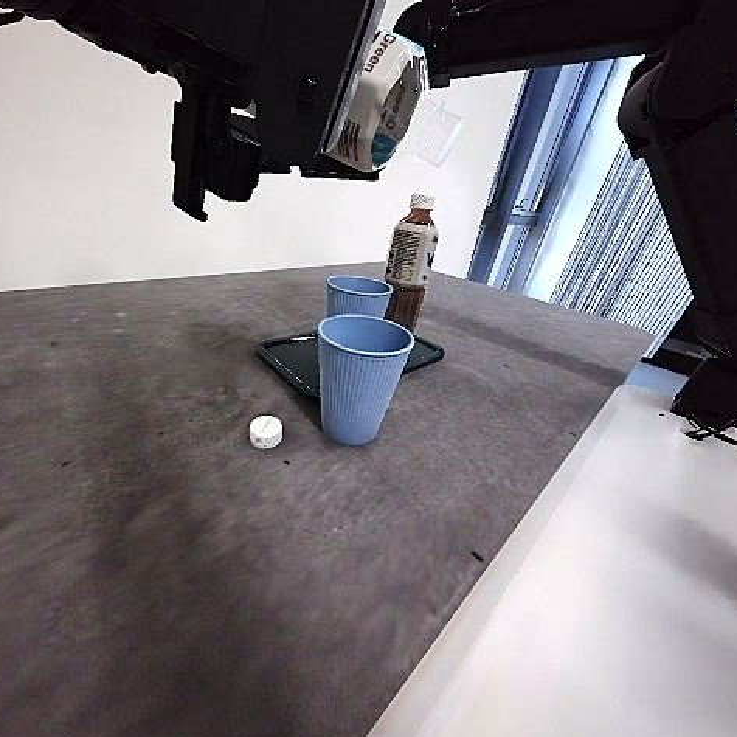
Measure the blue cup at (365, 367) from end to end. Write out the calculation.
Actual span ~ 12.2 cm
Endpoints: (365, 315), (365, 443)
Span in pixels = 443 - 315 = 128 px
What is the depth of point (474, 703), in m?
0.146
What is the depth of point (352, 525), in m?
0.222
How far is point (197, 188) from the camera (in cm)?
17.1
